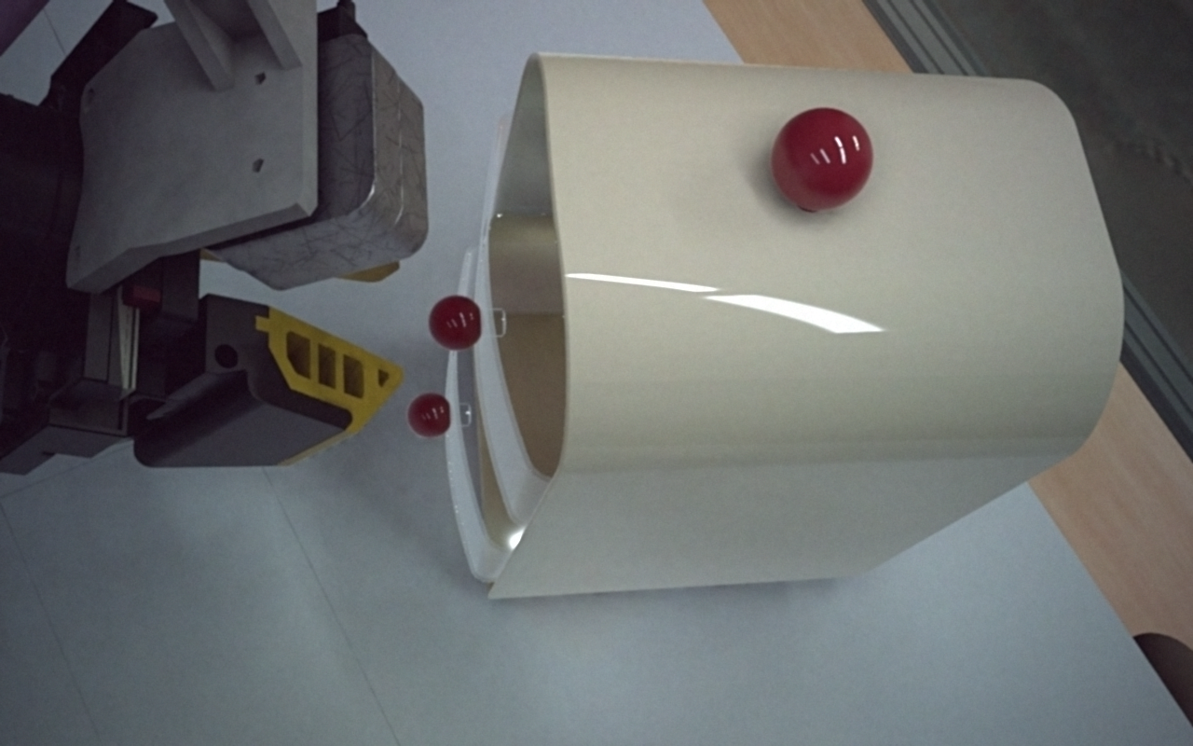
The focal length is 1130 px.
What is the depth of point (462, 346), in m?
0.338
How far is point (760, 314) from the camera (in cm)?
27.8
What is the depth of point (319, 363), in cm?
30.2
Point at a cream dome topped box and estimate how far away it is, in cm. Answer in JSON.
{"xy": [706, 415], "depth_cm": 28.4}
